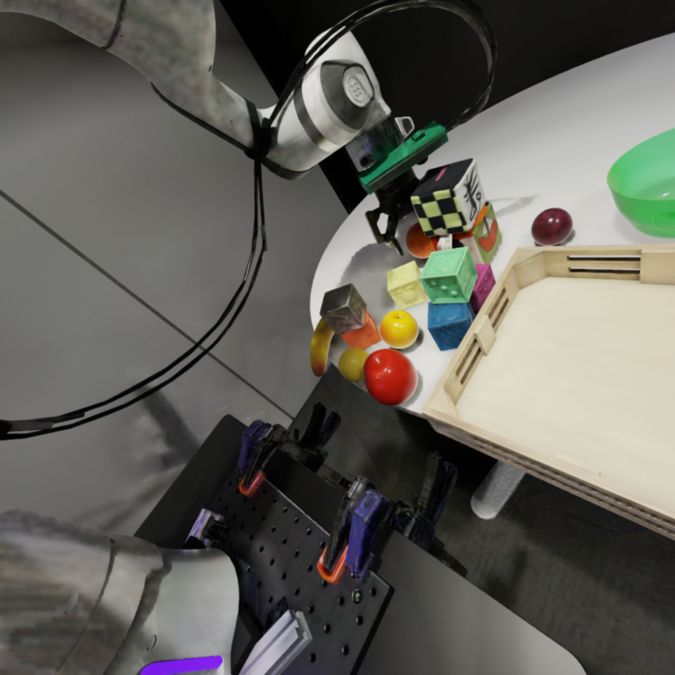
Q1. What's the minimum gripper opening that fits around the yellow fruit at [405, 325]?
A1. Roughly 59 millimeters.

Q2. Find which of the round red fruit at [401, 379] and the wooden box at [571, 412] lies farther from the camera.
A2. I'd go with the round red fruit.

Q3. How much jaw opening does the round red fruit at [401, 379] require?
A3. I'd put it at 75 millimeters.

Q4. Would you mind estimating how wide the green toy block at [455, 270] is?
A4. Something like 85 millimeters.

